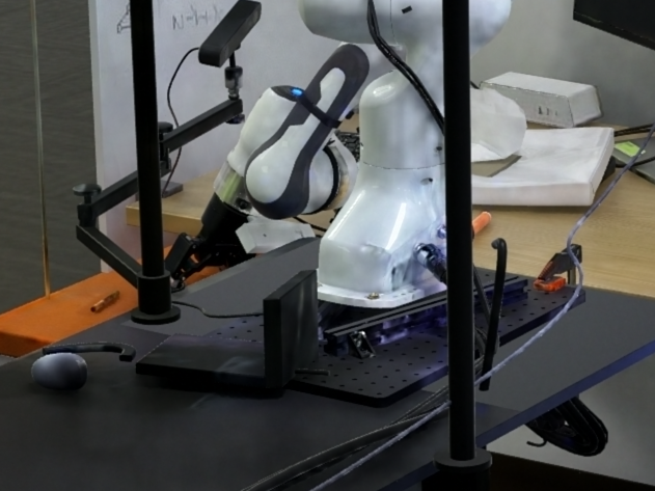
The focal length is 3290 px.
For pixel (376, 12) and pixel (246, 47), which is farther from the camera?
Pixel (246, 47).
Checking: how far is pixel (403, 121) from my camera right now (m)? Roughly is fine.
3.9 m.
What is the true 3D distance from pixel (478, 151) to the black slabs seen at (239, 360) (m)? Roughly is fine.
1.1 m.
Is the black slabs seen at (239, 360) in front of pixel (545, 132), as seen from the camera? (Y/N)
Y.
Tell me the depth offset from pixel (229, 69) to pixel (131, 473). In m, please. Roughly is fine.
-1.1 m.
